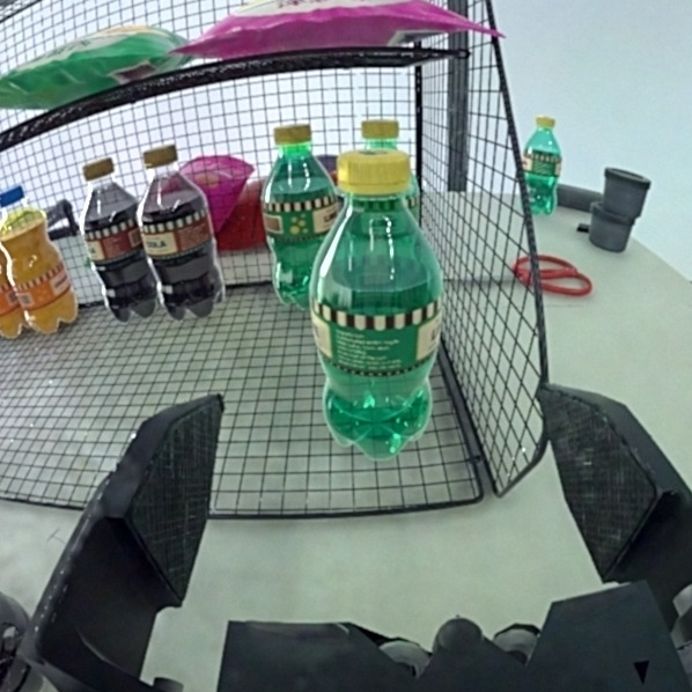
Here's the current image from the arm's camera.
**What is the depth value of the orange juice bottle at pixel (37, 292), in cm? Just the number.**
34

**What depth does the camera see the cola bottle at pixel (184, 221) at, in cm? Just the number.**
30

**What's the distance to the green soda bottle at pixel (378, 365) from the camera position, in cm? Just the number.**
18

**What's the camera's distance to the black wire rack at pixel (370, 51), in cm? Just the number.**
15

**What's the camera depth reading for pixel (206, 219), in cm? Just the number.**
32

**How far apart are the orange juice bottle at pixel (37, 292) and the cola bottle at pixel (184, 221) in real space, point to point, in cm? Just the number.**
19

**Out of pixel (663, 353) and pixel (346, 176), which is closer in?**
pixel (346, 176)

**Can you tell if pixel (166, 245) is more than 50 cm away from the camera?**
nope

